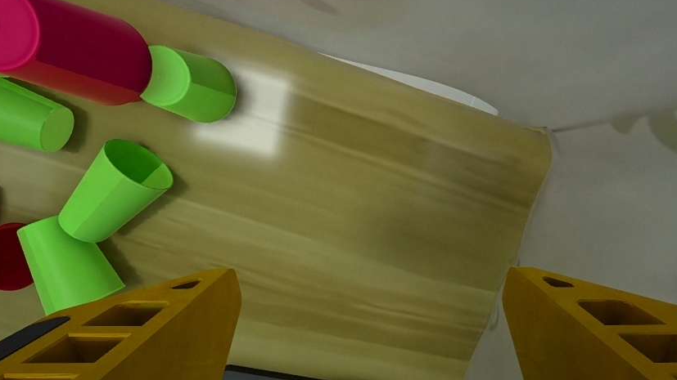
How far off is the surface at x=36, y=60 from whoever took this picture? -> That's 186 millimeters.
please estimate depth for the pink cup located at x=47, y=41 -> 186 millimeters or so.
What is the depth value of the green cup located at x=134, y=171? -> It's roughly 358 millimeters from the lens.
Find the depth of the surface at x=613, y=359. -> It's about 52 millimeters away.
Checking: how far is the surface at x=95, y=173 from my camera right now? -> It's roughly 308 millimeters from the lens.
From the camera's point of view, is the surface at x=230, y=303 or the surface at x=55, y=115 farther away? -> The surface at x=55, y=115 is further.
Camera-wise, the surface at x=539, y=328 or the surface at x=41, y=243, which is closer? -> Should be the surface at x=539, y=328.
